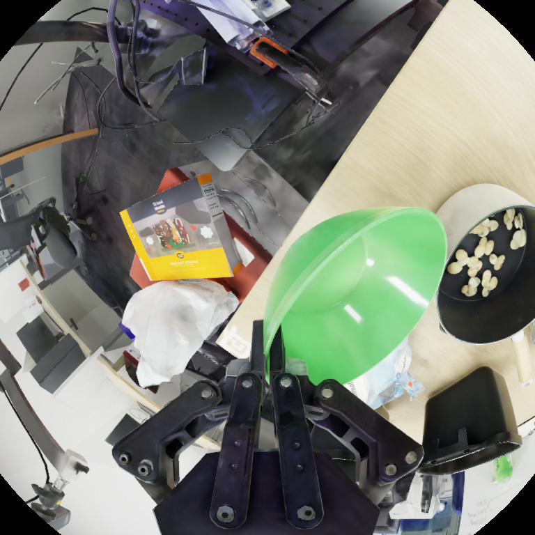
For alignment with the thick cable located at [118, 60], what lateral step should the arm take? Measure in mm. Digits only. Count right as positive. -217
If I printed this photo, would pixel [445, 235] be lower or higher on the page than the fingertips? higher
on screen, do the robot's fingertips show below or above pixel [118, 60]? below
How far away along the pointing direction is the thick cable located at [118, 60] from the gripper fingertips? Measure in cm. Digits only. 23.0
